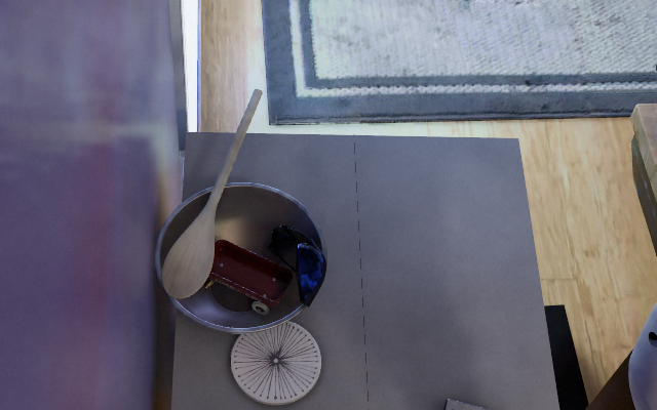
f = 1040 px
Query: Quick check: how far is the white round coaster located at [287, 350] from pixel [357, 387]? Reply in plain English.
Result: Best guess: 0.09 m.
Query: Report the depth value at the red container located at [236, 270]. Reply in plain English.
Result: The depth is 1.22 m.
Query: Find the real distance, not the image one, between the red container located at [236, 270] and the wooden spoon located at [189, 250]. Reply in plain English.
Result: 0.07 m or so.
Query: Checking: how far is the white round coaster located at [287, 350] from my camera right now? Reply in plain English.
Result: Maybe 1.20 m.
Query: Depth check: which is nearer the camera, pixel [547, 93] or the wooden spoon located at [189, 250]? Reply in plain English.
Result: It looks like the wooden spoon located at [189, 250] is nearer.
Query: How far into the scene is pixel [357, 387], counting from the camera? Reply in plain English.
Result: About 1.19 m.
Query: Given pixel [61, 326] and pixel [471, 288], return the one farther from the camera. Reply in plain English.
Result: Pixel [471, 288] is the farther one.
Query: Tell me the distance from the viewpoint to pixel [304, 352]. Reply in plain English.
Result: I'd say 1.20 m.
